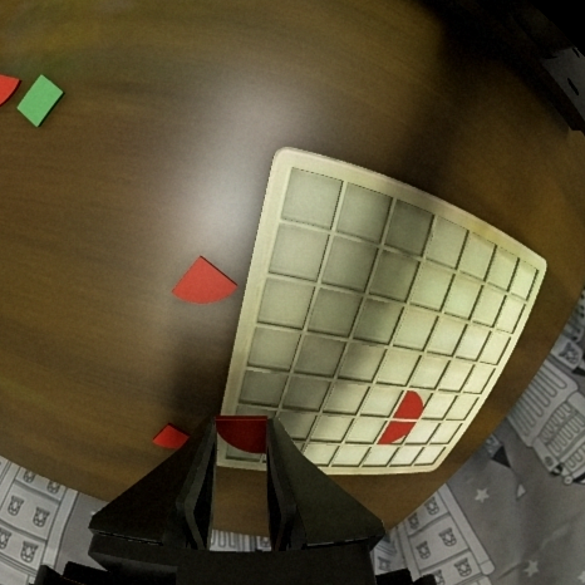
1. Depth check: is point (x=284, y=80) in front of the white grid board @ (x=426, y=323) from the camera's point of view?
Options: No | Yes
Yes
2. Which is closest to the camera between point (x=398, y=163) and point (x=417, y=339)?
Options: point (x=417, y=339) | point (x=398, y=163)
point (x=398, y=163)
3. Report the depth value at point (x=176, y=183).
Options: 13.9 cm | 9.4 cm | 6.3 cm
13.9 cm
4. Does point (x=448, y=59) appear closer to the camera than point (x=303, y=480) in this picture?
Options: No | Yes
No
5. The white grid board @ (x=426, y=323) is how far from point (x=448, y=59)?
Options: 29.5 cm | 17.2 cm
17.2 cm
6. please estimate depth for point (x=555, y=294)
Options: 146.7 cm | 75.6 cm | 20.1 cm | 39.0 cm
20.1 cm
